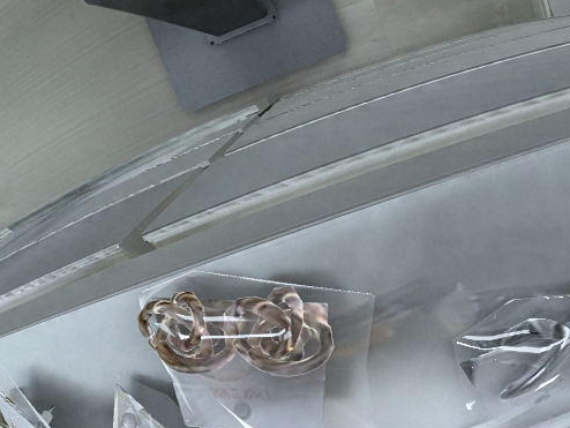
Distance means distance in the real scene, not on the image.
The Euclidean distance from point (124, 312) to point (519, 112) measures 0.2 meters.
From the viewpoint of this photo, point (73, 109) is 1.3 meters away.
The camera depth at point (14, 167) is 1.3 meters.
